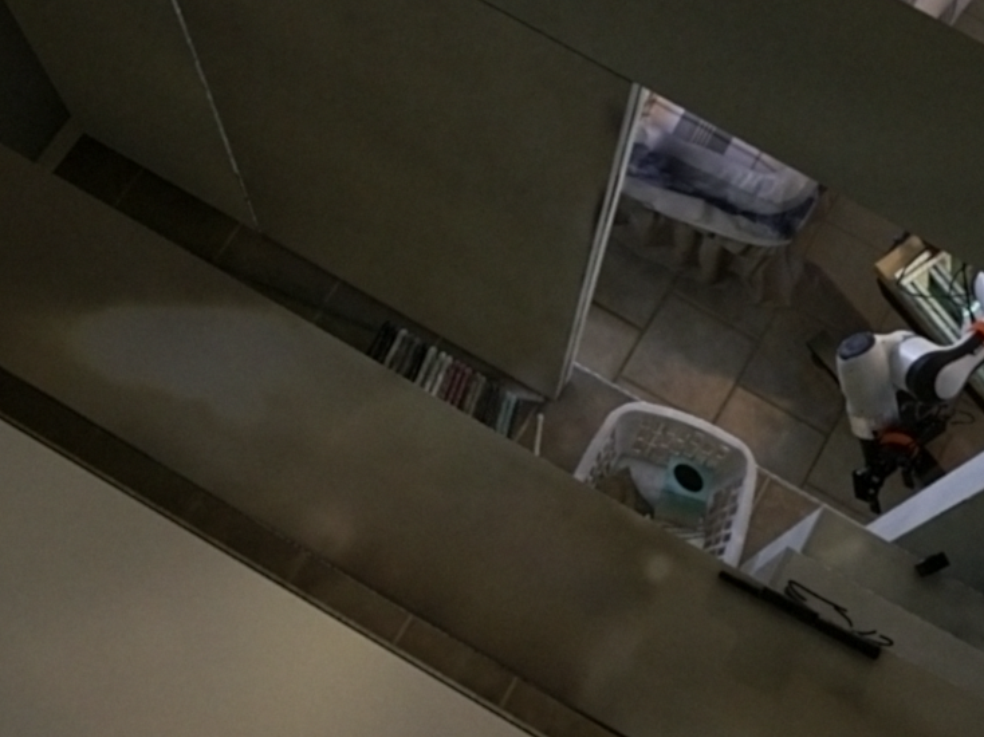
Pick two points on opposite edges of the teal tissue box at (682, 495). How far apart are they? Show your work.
Actual size ≈ 16.9 cm
Opposite edges: (674, 525), (693, 461)
Size in the image = √((693 − 674)² + (525 − 461)²) = 67 px
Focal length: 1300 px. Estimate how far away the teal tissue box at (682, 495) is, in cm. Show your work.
Depth = focal length × actual size ÷ size in the image = 1300 × 16.9 ÷ 67 = 327.9 cm
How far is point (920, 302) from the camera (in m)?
3.12
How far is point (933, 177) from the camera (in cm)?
168.0
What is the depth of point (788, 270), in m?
3.99
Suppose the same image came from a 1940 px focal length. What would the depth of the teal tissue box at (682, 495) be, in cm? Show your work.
Depth = focal length × actual size ÷ size in the image = 1940 × 16.9 ÷ 67 = 489.3 cm
